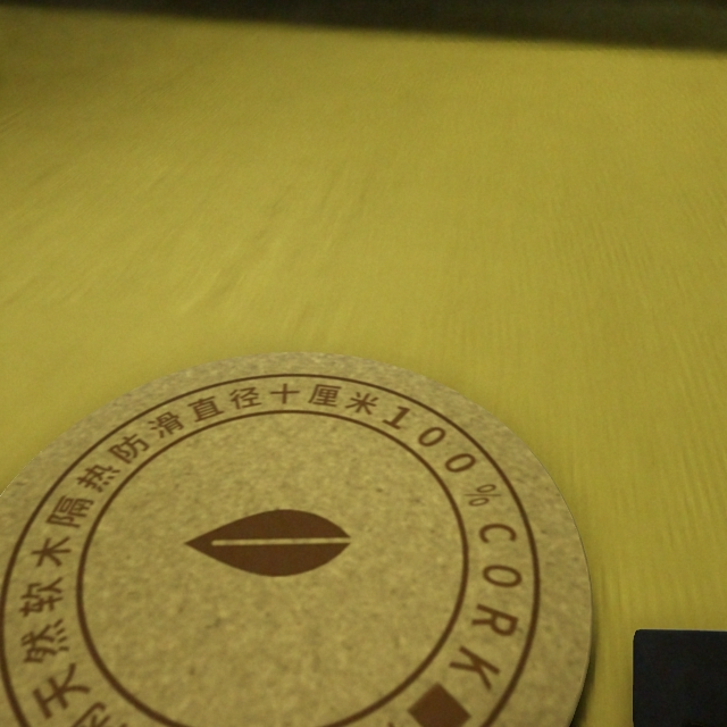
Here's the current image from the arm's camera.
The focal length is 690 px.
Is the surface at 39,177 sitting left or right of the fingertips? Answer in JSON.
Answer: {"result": "left"}
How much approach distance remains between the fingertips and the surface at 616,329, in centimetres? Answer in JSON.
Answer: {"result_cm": 7.2}
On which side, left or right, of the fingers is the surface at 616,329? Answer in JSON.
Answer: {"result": "right"}
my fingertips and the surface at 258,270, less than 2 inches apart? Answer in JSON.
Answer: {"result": false}
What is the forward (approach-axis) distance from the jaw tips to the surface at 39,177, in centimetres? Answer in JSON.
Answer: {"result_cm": 13.7}
